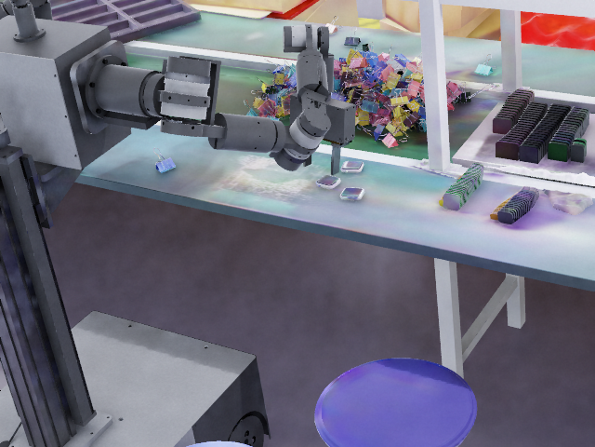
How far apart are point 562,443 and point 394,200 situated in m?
0.83

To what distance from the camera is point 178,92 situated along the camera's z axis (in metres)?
2.20

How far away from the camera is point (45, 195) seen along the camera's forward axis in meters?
2.41

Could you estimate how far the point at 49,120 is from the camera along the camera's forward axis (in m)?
2.35

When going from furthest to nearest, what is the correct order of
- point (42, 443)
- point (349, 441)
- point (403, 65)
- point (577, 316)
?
1. point (577, 316)
2. point (403, 65)
3. point (42, 443)
4. point (349, 441)

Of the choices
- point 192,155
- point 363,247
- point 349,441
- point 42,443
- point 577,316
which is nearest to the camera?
point 349,441

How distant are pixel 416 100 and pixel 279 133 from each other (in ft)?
2.37

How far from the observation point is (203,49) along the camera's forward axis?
3.50m

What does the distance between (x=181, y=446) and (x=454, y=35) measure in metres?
1.56

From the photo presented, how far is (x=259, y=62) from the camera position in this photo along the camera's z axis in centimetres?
336.4

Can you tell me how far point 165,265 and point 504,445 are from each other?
4.667 ft

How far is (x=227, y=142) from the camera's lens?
2.28 metres

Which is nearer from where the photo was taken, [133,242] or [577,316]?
[577,316]

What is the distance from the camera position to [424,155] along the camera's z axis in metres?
2.81

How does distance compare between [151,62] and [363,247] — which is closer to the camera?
[151,62]

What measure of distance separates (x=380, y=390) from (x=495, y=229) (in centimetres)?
42.7

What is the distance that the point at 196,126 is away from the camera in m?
2.22

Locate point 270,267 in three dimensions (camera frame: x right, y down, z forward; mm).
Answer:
(-91, 146, 3800)

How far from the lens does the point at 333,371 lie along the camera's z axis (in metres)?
3.29

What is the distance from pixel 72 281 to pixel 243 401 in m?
1.23

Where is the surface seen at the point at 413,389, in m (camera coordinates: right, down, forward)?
(0.250, 0.359, 2.485)

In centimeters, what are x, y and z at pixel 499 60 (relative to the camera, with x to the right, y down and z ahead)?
(55.8, -45.0, 316.9)

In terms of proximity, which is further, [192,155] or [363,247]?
[363,247]
